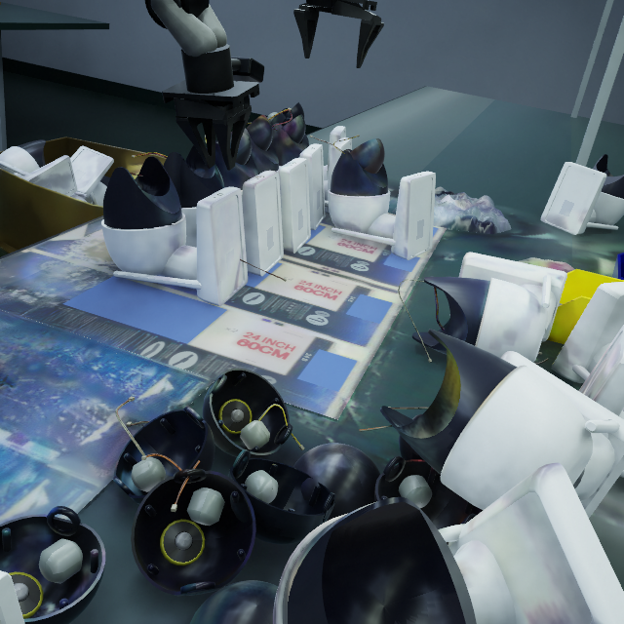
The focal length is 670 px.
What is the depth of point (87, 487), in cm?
56.5
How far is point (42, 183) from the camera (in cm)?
162.6
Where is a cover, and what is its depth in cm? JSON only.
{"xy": [201, 531], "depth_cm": 52.1}
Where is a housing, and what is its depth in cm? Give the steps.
Location: (150, 216)
Edge pixels: (103, 208), (245, 247)
Span in pixels = sqrt((245 - 103)^2 + (247 - 208)^2) = 147 px
True span ≈ 20.1 cm
Depth = focal length * true span / span in pixels = 670 * 20.1 / 147 = 91.6 cm
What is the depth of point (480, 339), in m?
0.797
